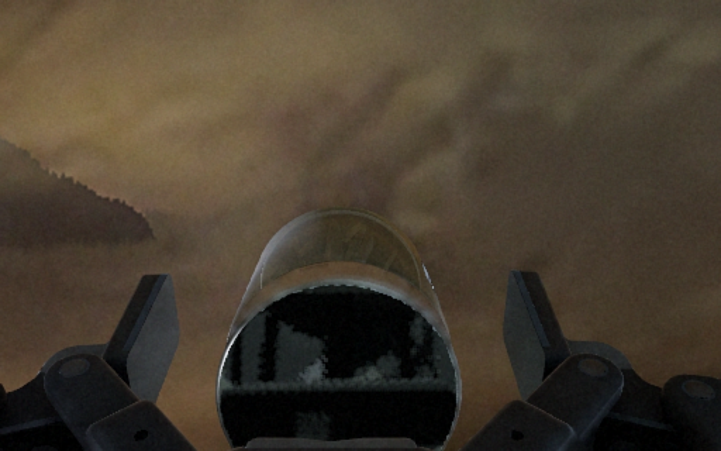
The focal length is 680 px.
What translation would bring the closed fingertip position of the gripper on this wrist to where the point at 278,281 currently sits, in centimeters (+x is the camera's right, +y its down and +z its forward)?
(-1.9, 0.3, 0.9)

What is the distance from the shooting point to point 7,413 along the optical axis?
132 millimetres

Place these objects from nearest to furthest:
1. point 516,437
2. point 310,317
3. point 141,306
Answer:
1. point 516,437
2. point 141,306
3. point 310,317

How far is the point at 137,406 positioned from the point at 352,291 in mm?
79

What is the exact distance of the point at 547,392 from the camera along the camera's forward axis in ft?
0.418

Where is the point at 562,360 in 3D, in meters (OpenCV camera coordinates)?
(0.042, 0.028, 0.142)

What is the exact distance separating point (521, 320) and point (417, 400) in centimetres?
4.9

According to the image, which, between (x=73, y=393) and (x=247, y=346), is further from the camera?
(x=247, y=346)

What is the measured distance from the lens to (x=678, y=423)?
124mm

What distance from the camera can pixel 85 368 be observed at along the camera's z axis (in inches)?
5.25

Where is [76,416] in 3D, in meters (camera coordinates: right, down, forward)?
(-0.051, 0.034, 0.122)

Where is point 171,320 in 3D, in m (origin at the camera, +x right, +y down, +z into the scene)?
(-0.049, 0.024, 0.175)

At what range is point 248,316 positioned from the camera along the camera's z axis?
0.189 m

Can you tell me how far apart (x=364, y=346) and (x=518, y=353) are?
46 mm

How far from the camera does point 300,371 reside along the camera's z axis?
193mm

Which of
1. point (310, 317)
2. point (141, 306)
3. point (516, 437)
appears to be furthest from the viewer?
point (310, 317)

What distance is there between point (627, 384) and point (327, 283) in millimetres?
81

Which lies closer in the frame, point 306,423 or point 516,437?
point 516,437

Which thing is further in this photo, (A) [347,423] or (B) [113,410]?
(A) [347,423]

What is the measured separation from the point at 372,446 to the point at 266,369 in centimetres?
7.7

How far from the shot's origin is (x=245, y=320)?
18.9cm

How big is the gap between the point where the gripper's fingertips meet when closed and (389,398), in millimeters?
38

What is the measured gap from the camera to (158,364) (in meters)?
0.164

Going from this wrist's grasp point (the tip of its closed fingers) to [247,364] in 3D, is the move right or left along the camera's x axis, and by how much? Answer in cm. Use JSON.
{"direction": "left", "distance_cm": 2.7}

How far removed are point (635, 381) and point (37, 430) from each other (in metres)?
0.118

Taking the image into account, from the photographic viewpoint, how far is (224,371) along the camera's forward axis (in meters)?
0.192
